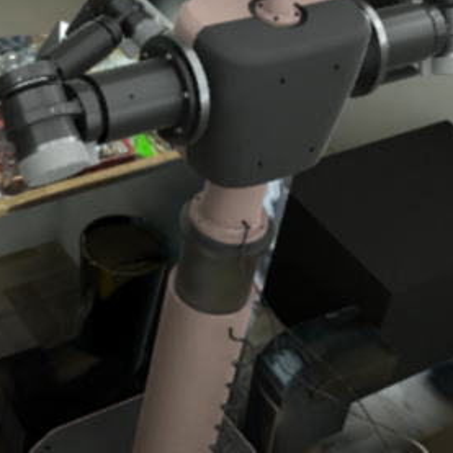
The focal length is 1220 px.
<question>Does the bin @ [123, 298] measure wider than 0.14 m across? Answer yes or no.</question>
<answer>Yes.</answer>
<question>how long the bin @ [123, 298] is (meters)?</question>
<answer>0.34</answer>
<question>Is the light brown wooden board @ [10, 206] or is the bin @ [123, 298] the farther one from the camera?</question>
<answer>bin</answer>
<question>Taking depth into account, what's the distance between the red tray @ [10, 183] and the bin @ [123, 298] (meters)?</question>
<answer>0.65</answer>
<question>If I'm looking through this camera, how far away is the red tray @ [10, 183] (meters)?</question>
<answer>2.28</answer>
